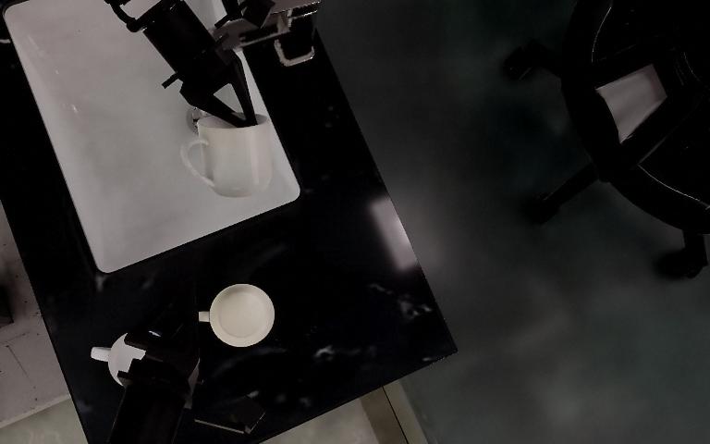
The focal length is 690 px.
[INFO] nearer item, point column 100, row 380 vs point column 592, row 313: point column 100, row 380
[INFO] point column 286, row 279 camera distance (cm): 97.5
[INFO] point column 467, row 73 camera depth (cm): 164.8
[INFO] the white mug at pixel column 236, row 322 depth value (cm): 86.3
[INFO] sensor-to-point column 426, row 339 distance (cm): 98.4
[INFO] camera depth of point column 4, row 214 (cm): 153.3
